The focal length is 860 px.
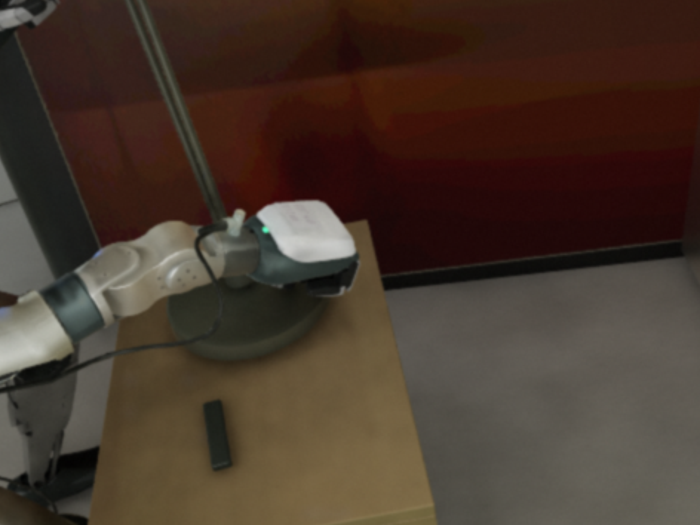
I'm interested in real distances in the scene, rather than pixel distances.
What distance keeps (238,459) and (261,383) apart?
0.339 ft

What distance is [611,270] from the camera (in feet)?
5.611

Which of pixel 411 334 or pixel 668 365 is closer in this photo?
pixel 668 365

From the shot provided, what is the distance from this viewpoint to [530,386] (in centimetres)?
149.5

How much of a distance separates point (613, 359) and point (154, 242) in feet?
3.225

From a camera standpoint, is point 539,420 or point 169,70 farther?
point 539,420

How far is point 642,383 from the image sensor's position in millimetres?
1465

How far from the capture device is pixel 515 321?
64.28 inches

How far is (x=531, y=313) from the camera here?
1643mm

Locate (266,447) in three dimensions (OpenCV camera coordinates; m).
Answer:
(-0.084, 0.184, 0.853)

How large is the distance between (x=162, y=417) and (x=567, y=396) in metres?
0.801

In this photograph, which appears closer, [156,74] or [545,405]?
[156,74]

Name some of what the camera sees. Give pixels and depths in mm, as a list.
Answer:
- dark rectangular bar [214,417]: 882 mm

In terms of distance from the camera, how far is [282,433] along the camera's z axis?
2.836 ft

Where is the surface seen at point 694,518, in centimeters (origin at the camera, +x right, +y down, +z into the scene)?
(50.3, 37.3, 124.6)

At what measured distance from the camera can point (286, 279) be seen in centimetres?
87.2

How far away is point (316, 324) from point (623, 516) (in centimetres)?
60.4

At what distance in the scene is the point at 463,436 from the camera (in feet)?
4.682
